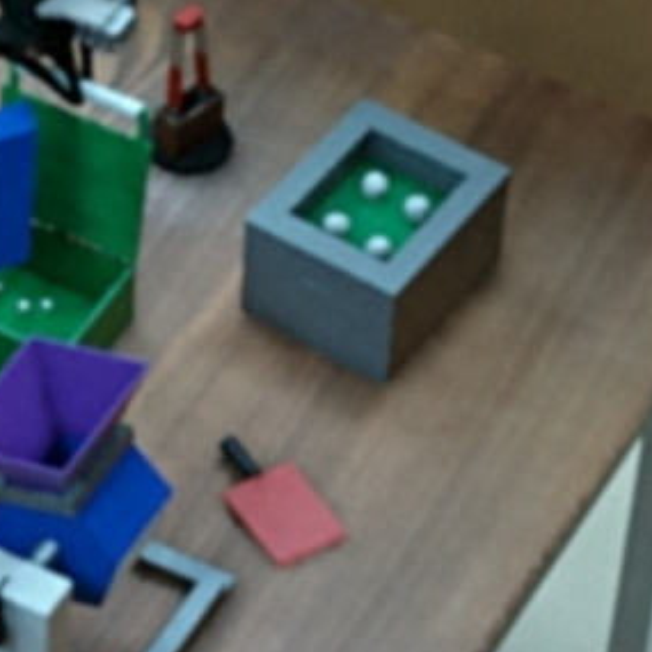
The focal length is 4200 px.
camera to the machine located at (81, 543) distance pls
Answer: 334 centimetres
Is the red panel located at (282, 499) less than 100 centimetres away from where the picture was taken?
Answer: no
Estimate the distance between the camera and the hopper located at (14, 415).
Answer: 336 centimetres
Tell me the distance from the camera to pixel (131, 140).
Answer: 361 centimetres
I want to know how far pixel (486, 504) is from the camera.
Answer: 361 centimetres
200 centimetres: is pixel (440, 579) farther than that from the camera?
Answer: yes
